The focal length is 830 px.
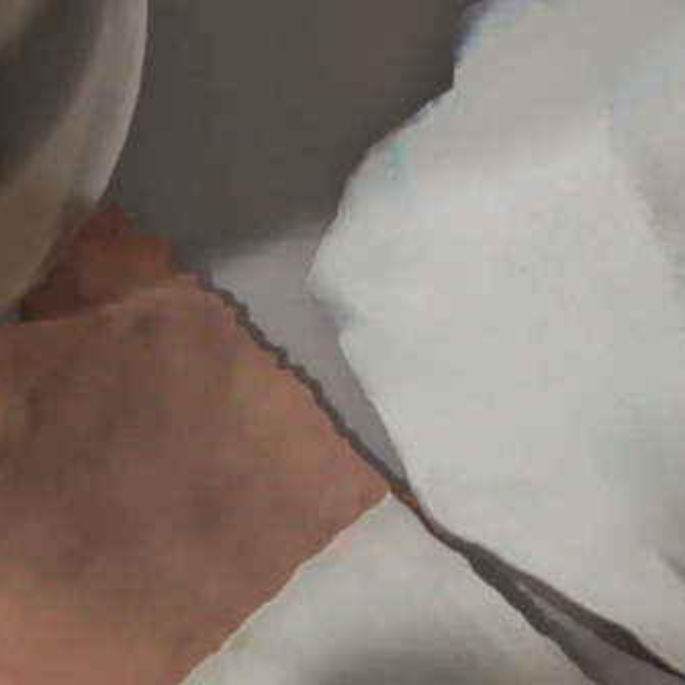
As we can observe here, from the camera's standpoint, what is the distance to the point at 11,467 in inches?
4.94

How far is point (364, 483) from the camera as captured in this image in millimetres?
133

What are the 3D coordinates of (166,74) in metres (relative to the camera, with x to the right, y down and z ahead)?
(-0.027, -0.040, 0.128)

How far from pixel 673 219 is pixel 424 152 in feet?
0.111

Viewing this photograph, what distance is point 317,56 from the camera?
13.1cm

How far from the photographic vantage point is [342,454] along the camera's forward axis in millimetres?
132

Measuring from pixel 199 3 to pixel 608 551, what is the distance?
103mm

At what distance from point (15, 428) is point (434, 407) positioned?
0.065 metres

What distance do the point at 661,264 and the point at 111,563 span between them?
91 millimetres

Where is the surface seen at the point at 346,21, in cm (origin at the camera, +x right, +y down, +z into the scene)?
(0.0, -4.7, 13.2)

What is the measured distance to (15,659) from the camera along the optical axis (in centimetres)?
12.7

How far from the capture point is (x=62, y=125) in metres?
0.064

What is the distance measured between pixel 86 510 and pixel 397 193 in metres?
0.068

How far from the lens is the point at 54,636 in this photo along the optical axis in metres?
0.128

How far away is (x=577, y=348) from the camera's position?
0.398ft

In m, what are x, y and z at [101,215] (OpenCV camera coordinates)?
(-0.037, -0.019, 0.125)

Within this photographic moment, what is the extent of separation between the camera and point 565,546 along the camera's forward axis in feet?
0.437
